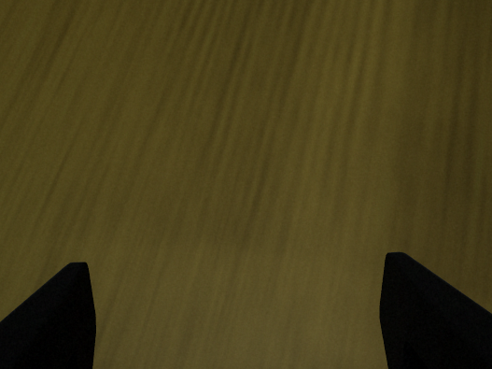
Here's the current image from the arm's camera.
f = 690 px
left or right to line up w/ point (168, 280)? Left
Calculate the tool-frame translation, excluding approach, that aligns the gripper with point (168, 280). Left: 1.7 cm, down: 4.7 cm
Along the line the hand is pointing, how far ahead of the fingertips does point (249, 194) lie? Approximately 7.7 cm
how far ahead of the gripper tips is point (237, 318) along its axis Approximately 4.6 cm
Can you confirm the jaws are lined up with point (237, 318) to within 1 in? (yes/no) No
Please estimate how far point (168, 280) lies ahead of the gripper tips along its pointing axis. Approximately 5.6 cm
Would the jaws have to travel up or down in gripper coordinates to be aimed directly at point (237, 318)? Down
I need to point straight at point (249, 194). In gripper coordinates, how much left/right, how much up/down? Right: 0.6 cm, down: 3.3 cm
